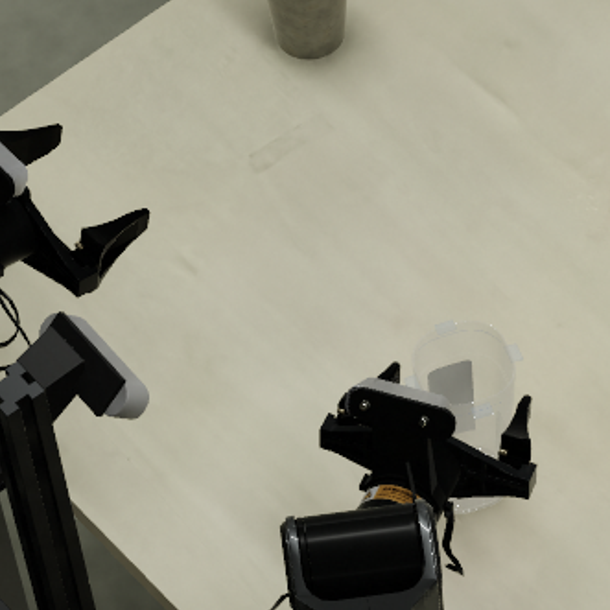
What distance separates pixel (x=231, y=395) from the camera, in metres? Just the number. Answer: 2.62
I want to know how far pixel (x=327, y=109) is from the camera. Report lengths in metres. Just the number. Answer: 2.78
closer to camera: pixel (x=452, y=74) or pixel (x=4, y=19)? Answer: pixel (x=452, y=74)
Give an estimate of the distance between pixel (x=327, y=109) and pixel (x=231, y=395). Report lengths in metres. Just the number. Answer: 0.30
